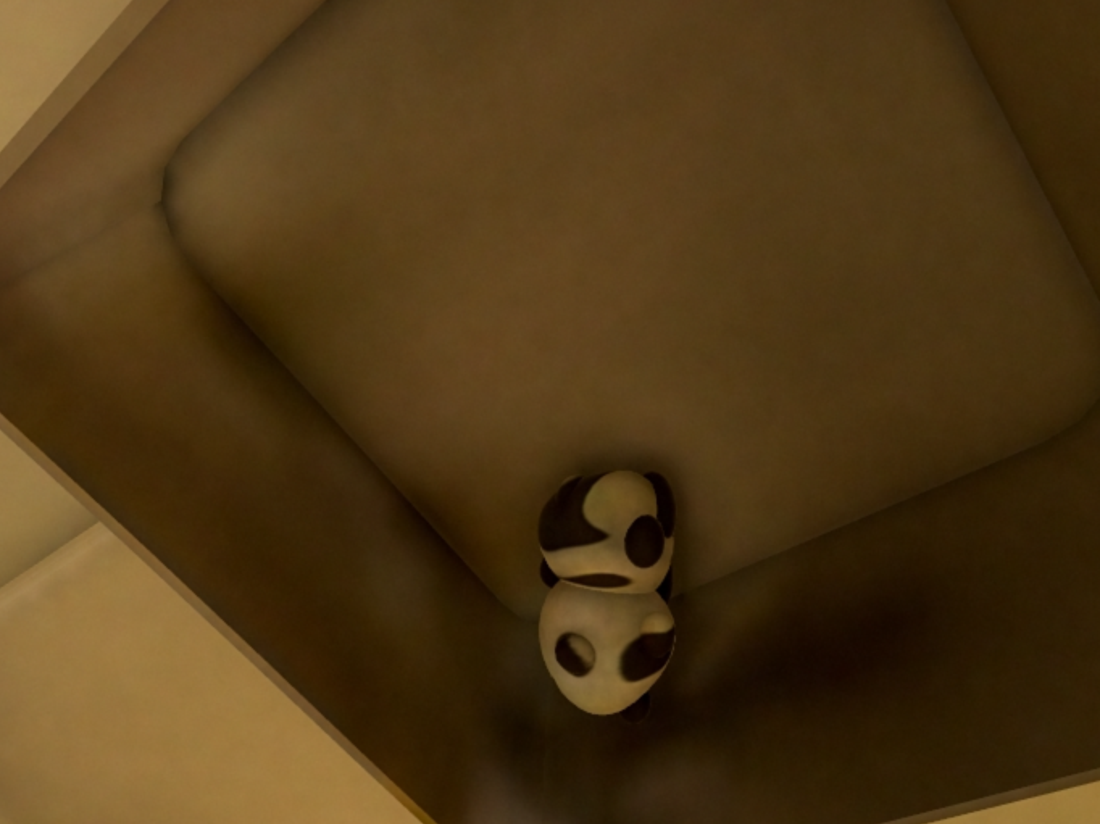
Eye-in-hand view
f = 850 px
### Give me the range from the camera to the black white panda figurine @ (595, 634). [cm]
~19.2 centimeters

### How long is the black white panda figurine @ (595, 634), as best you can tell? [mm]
~54 millimeters

